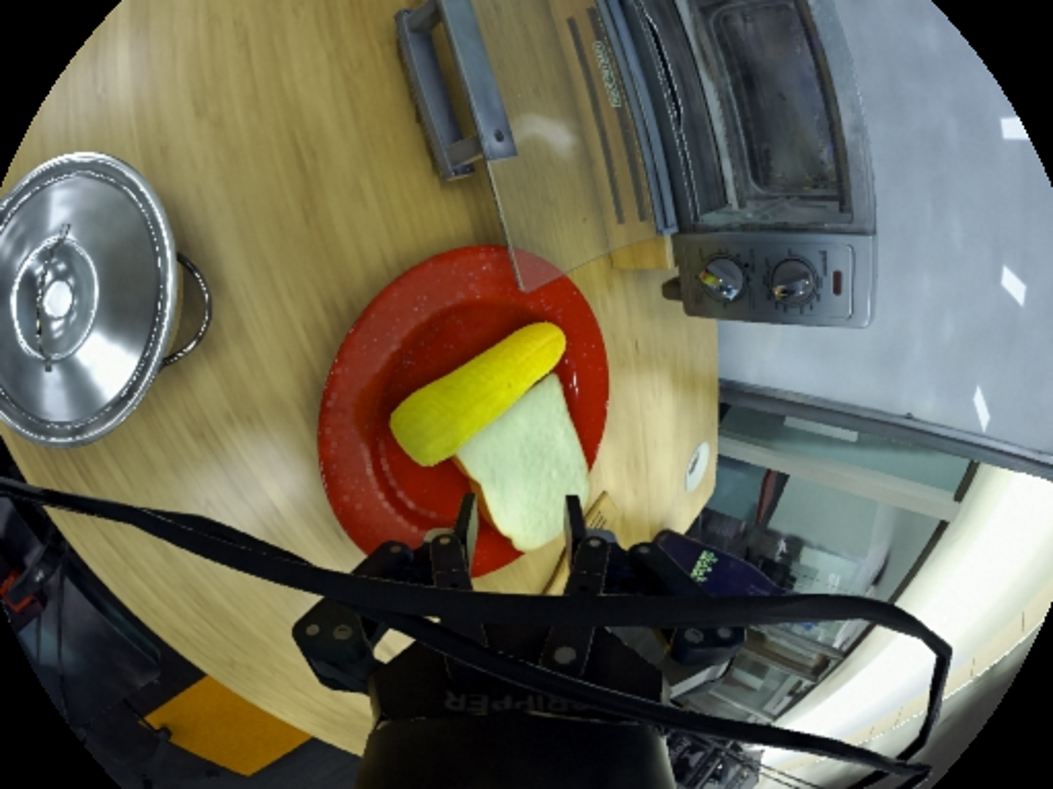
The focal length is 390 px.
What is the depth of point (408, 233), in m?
0.226
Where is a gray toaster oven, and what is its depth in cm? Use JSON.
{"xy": [692, 79], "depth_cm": 28.8}
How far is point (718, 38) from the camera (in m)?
0.295
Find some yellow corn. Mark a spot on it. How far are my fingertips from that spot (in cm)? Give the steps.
Where the fingertips would meet: pixel (521, 510), depth: about 18.7 cm
Yellow corn: pixel (420, 430), depth: about 21.7 cm
Ahead = object depth - fingertip depth = 21.7 - 18.7 = 3.0 cm
Right of the fingertips: about -5.8 cm
Down from the fingertips: about -3.7 cm
Total distance = sqrt(ahead^2 + right^2 + down^2) = sqrt(3.0^2 + (-5.8)^2 + (-3.7)^2) = 7.5 cm
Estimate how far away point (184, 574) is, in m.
0.159
